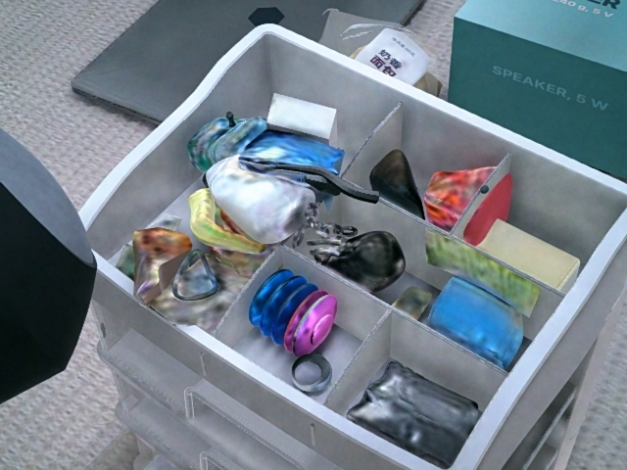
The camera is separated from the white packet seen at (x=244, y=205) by 424mm.
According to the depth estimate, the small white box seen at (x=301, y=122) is 459mm from the camera.
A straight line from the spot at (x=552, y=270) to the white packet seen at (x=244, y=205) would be 138mm long.
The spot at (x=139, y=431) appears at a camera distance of 554mm.
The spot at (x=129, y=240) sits 487mm from the camera.
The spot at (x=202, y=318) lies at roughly 427mm from the camera.
